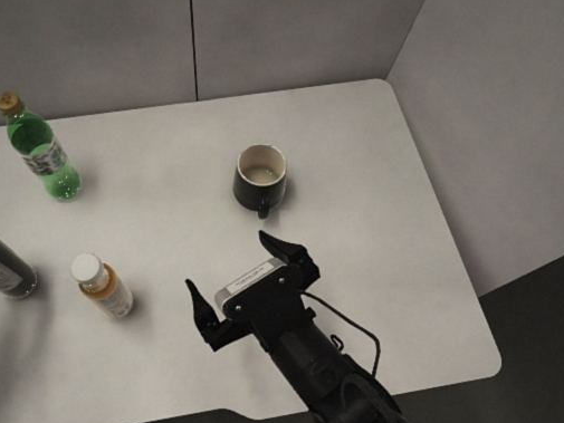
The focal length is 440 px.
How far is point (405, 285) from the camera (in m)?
0.745
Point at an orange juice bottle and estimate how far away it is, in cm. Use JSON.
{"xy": [118, 300], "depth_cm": 64.7}
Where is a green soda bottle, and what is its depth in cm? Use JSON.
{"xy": [56, 166], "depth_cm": 70.4}
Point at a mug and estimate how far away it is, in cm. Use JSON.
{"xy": [267, 174], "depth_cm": 81.8}
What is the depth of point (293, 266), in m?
0.407
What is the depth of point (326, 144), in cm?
85.9
